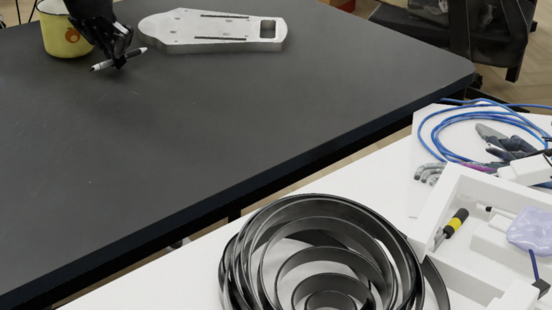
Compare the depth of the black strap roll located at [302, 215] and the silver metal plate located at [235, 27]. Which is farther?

The silver metal plate.

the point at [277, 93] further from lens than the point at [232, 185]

Yes.

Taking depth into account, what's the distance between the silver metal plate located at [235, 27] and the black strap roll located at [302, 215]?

62.2 centimetres.

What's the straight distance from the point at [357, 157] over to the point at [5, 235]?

168.4 centimetres.

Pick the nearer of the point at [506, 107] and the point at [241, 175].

The point at [241, 175].

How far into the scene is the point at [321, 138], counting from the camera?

103.8 centimetres.

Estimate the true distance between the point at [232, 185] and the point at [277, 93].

27.8 centimetres.

